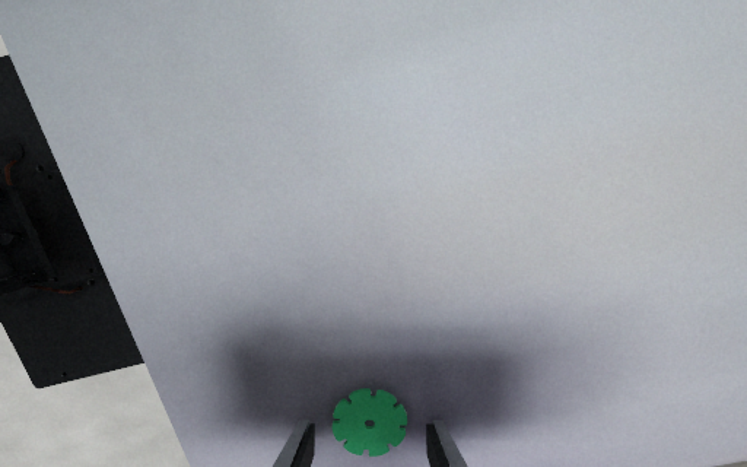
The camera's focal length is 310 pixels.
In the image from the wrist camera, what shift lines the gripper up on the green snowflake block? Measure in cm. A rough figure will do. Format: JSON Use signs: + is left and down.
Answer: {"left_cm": -1, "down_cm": 0}
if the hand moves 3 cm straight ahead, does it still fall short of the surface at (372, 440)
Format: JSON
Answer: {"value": false}
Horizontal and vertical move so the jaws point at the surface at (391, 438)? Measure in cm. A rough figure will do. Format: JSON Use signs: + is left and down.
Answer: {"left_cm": -1, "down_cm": 1}
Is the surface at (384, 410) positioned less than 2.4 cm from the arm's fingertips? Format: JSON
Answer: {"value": true}
